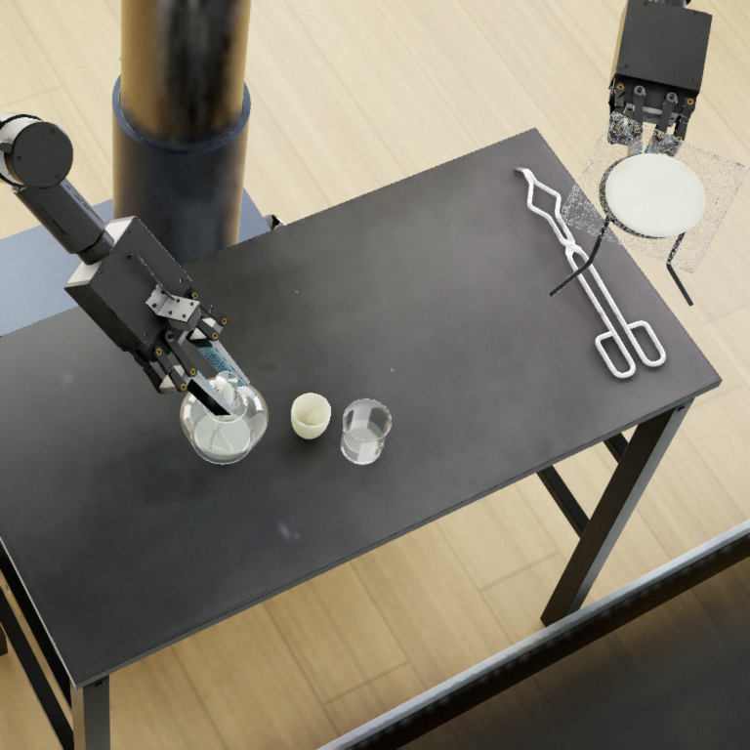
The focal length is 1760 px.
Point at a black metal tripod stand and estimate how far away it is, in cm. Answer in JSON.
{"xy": [591, 258], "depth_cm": 184.1}
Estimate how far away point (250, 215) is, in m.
2.632
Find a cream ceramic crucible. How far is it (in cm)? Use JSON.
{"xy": [311, 421], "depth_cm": 191.9}
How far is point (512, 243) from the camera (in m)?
2.082
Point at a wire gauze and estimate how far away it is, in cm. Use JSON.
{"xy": [675, 201], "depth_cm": 178.1}
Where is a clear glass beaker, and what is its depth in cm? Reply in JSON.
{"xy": [362, 448], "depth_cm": 187.0}
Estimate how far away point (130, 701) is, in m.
2.510
